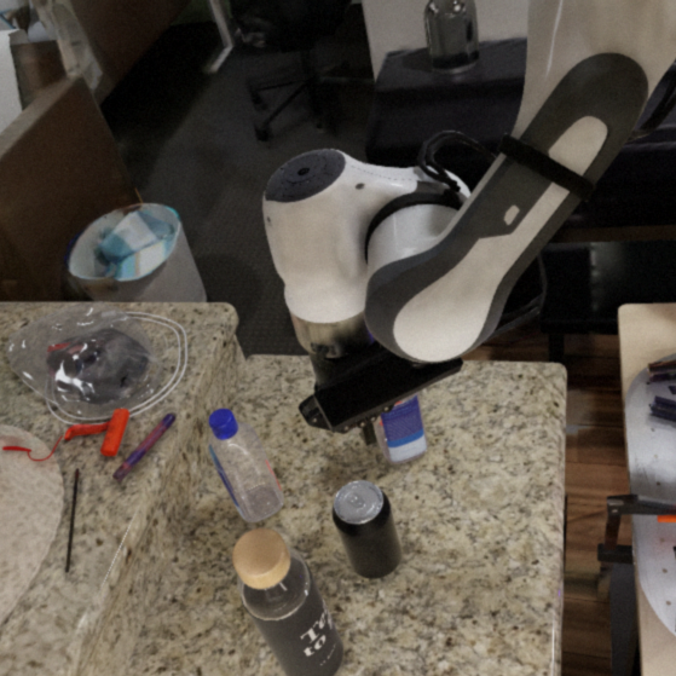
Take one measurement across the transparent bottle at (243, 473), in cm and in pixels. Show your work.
Real span ~ 6.1 cm
Edge pixels: (223, 484), (269, 461)
Span in pixels = sqrt((269 - 223)**2 + (484 - 461)**2) = 51 px
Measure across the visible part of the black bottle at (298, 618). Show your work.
Real span ~ 6.9 cm
Edge pixels: (264, 639), (325, 602)
Span in pixels = sqrt((325 - 264)**2 + (639 - 602)**2) = 71 px
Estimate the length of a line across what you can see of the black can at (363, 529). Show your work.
Real span ~ 6.4 cm
Edge pixels: (339, 538), (394, 520)
Span in pixels = sqrt((394 - 339)**2 + (538 - 520)**2) = 58 px
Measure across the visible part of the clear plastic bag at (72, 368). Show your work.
Real span ~ 17.6 cm
Edge pixels: (30, 387), (147, 336)
Span in pixels = sqrt((147 - 30)**2 + (387 - 336)**2) = 128 px
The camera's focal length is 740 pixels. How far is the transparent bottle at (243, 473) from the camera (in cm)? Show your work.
Distance = focal length * real span / span in pixels = 740 * 6.1 / 51 = 88.5 cm
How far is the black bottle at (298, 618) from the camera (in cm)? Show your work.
Distance = focal length * real span / span in pixels = 740 * 6.9 / 71 = 71.9 cm
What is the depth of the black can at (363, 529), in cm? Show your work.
Distance = focal length * real span / span in pixels = 740 * 6.4 / 58 = 81.7 cm
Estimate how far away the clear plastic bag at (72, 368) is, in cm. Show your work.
Distance = focal length * real span / span in pixels = 740 * 17.6 / 128 = 101.8 cm
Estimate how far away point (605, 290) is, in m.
1.728
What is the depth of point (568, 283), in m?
1.768
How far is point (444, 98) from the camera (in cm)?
190.1
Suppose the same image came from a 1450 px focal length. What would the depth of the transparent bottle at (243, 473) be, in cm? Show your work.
Distance = focal length * real span / span in pixels = 1450 * 6.1 / 51 = 173.4 cm
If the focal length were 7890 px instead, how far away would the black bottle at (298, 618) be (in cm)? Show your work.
Distance = focal length * real span / span in pixels = 7890 * 6.9 / 71 = 766.8 cm
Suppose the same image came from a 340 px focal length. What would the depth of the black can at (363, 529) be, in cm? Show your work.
Distance = focal length * real span / span in pixels = 340 * 6.4 / 58 = 37.5 cm
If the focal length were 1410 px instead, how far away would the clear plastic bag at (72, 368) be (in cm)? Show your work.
Distance = focal length * real span / span in pixels = 1410 * 17.6 / 128 = 193.9 cm
